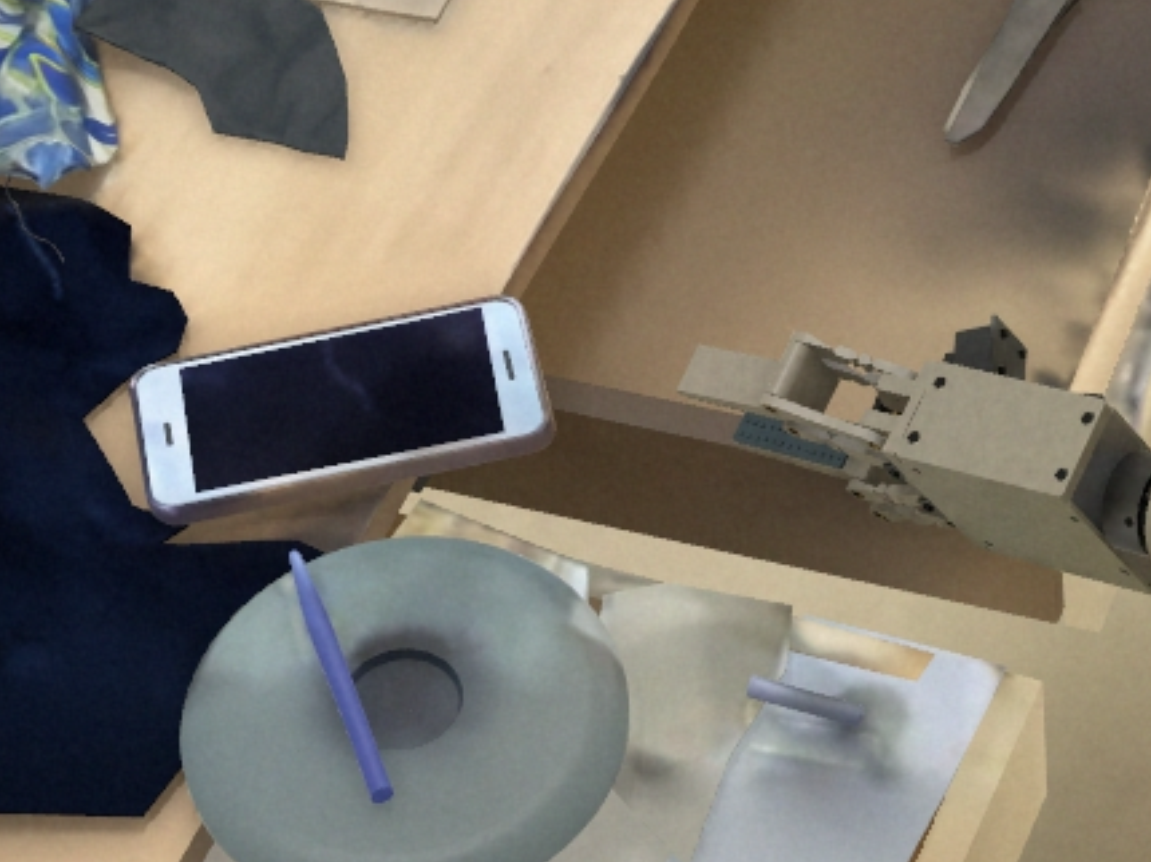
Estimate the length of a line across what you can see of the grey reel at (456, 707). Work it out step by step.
Actual span ~ 16.9 cm
Edge pixels: (190, 797), (617, 654)
Apparent span = sqrt((617 - 190)**2 + (797 - 654)**2) = 450 px
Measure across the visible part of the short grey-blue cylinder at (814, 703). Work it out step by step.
Actual span ~ 4.5 cm
Edge pixels: (747, 685), (861, 716)
Apparent span = sqrt((861 - 747)**2 + (716 - 685)**2) = 118 px
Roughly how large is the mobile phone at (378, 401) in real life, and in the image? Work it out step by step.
Actual span ~ 16.3 cm
Edge pixels: (139, 450), (540, 369)
Apparent span = sqrt((540 - 139)**2 + (450 - 369)**2) = 409 px
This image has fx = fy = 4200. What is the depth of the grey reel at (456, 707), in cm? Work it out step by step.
Depth = focal length * actual span / apparent span = 4200 * 16.9 / 450 = 157.7 cm
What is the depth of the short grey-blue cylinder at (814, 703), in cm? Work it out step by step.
Depth = focal length * actual span / apparent span = 4200 * 4.5 / 118 = 160.2 cm
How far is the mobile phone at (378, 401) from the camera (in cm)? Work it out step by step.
Depth = focal length * actual span / apparent span = 4200 * 16.3 / 409 = 167.4 cm
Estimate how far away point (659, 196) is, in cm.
188.8
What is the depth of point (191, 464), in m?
1.669
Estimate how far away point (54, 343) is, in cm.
173.0
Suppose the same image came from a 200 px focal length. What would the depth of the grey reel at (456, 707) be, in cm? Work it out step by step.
Depth = focal length * actual span / apparent span = 200 * 16.9 / 450 = 7.5 cm
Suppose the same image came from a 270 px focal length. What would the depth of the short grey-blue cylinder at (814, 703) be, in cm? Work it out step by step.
Depth = focal length * actual span / apparent span = 270 * 4.5 / 118 = 10.3 cm
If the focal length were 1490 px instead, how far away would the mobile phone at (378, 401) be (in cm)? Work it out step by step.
Depth = focal length * actual span / apparent span = 1490 * 16.3 / 409 = 59.4 cm
